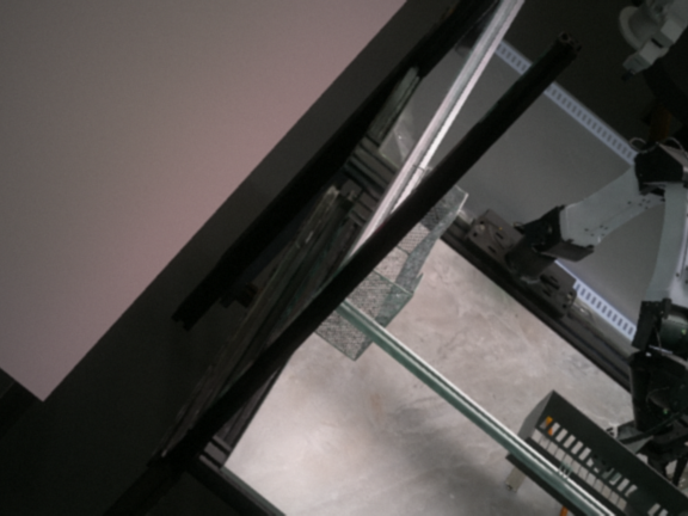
Not the pixel distance, the real one: how far is the hanging mesh basket at (405, 287) from the spot at pixel (486, 510)? Tell me briefly.
Answer: About 1.7ft apart.
Find the real distance, not the image one, between the spot at pixel (381, 321) and the spot at pixel (346, 225). Tell me briefly.
Answer: 2.1ft
What's the range from the camera to the hanging mesh basket at (405, 287)? Answer in a sentence.
Answer: I'd estimate 14.4ft.
How far into the scene is the spot at pixel (346, 225), counting from the camera? Tell me briefly.
Answer: 16.3ft, roughly.
What's the camera's distance to the spot at pixel (486, 510)? Tell me briefly.
Answer: Estimated at 15.6ft.
what's the real distance the spot at pixel (269, 292) to the spot at pixel (362, 475)
Answer in a sentence.
Answer: I get 1.2ft.
Distance of the spot at pixel (362, 475) from the lens? Tell me briefly.
Answer: Somewhere near 15.3ft.
Tell me how far it is between the spot at pixel (564, 275) and the spot at pixel (513, 475). Tell me briefly.
Answer: Around 1.5ft, point to point.
